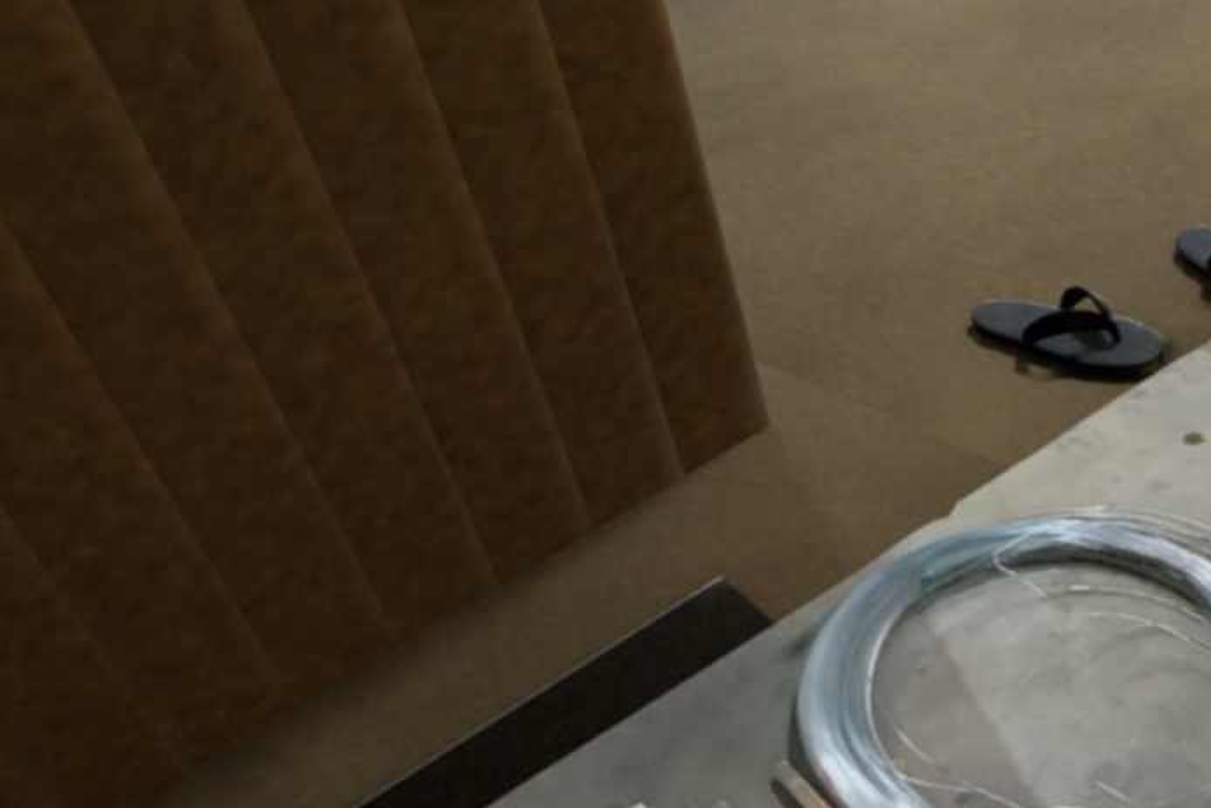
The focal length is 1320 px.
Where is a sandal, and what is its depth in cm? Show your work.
Location: (1091, 337)
Edges: (1058, 364), (1085, 289)
Span in the image = sqrt((1085 - 1058)^2 + (364 - 289)^2) = 80 px
Physical span ≈ 10.3 cm
Distance from the camera = focal length * physical span / span in the image = 1320 * 10.3 / 80 = 170.0 cm
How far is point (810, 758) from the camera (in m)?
1.062
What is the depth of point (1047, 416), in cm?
162.4
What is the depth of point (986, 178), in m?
2.134
